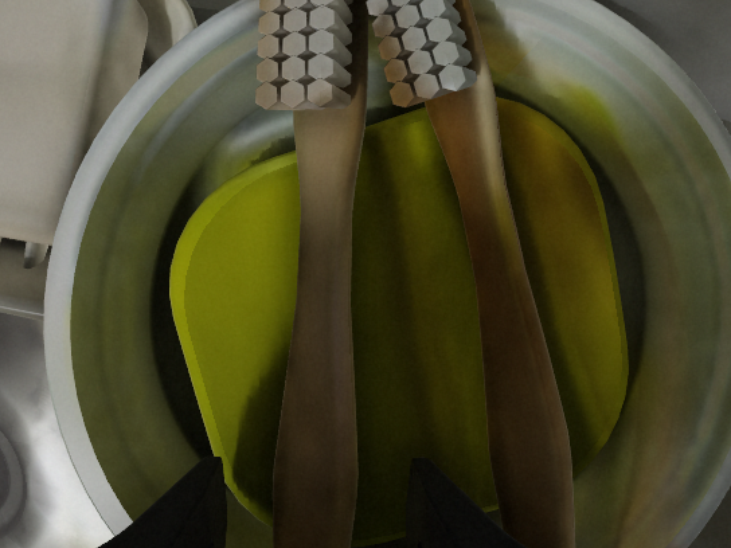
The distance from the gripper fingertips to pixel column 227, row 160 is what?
Roughly 6.7 cm.
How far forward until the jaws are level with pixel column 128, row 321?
Approx. 2.4 cm.
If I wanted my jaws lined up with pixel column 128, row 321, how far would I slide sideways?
Roughly 3.7 cm left.
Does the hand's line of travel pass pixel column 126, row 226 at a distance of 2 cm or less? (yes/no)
No
